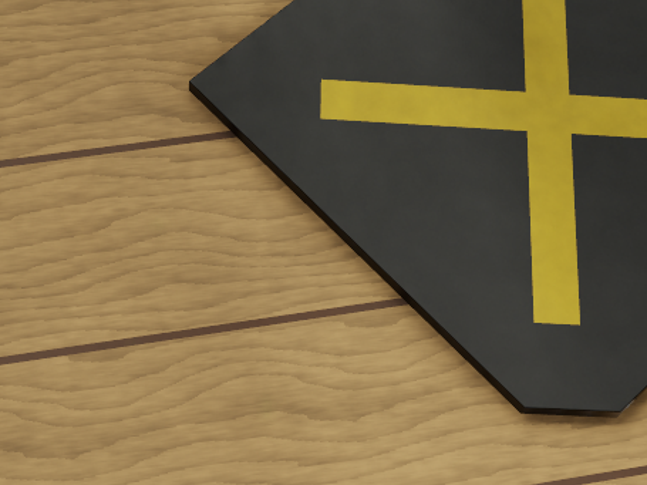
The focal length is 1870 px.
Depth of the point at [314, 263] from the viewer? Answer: Its depth is about 44.4 cm.
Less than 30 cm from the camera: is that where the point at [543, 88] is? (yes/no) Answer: no
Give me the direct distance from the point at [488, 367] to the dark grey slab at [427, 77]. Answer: About 7.8 cm.
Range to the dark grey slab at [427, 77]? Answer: About 46.3 cm from the camera.
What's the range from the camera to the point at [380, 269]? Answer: I'd say 44.1 cm.
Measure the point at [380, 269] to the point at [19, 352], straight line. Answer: The distance is about 8.6 cm.
